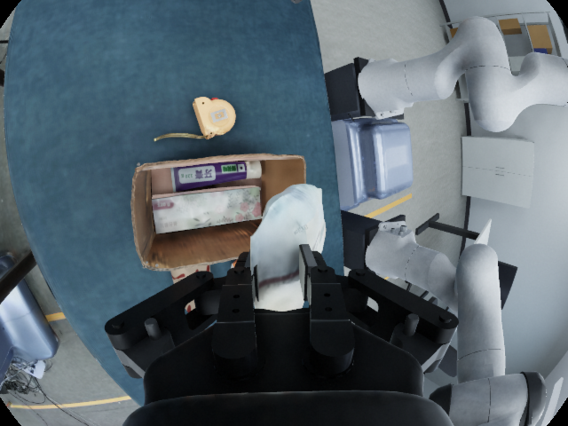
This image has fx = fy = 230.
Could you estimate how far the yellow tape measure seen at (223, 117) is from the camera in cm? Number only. 37.0
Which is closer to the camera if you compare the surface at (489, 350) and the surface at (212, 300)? surface at (212, 300)
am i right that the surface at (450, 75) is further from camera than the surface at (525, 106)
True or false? True
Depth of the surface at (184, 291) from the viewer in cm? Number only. 9.0
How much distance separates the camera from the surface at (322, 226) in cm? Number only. 21.1
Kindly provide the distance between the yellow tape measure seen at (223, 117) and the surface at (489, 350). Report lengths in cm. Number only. 65.3
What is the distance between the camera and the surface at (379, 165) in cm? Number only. 61.6
